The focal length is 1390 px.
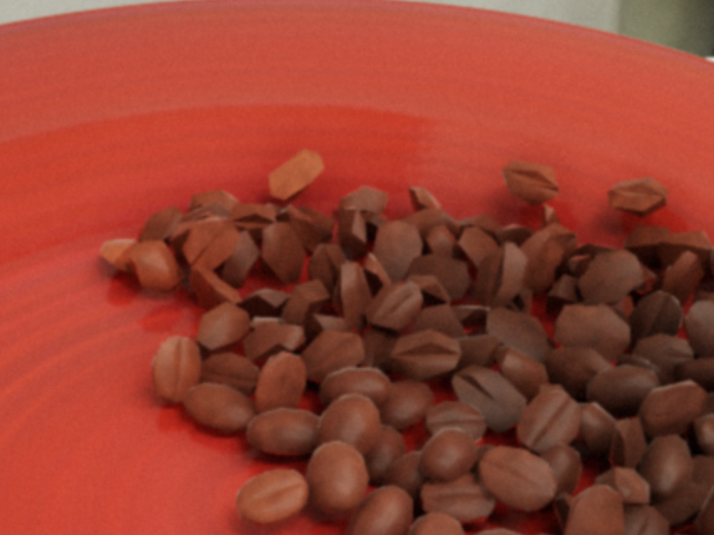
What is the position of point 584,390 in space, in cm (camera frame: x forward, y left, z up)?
(21.7, -3.6, -1.9)

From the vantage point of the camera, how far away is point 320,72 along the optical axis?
0.280 m

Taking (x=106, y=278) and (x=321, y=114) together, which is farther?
(x=321, y=114)

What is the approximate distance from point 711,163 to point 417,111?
0.058 meters

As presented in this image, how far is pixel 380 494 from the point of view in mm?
191

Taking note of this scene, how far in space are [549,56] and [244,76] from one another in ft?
0.199

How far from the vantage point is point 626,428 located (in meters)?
0.195

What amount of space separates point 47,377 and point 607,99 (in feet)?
0.385

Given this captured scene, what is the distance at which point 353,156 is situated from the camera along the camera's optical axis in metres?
0.270

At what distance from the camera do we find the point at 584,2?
1204 millimetres

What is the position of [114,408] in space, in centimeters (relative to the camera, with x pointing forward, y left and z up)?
(21.7, 3.7, -2.2)

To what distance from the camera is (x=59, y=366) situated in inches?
8.94

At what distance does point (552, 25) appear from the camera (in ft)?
0.928

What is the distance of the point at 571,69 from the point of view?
0.900 ft

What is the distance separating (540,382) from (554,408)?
0.045 ft

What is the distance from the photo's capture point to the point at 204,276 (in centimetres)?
23.6

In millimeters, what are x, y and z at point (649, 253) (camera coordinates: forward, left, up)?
(242, -51, 3)

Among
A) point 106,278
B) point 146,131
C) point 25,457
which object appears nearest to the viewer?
point 25,457

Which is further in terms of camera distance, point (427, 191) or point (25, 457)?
point (427, 191)

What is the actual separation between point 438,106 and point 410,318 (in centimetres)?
6.3

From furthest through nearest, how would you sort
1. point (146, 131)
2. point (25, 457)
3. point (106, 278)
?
point (146, 131) → point (106, 278) → point (25, 457)

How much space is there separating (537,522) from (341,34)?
127 millimetres
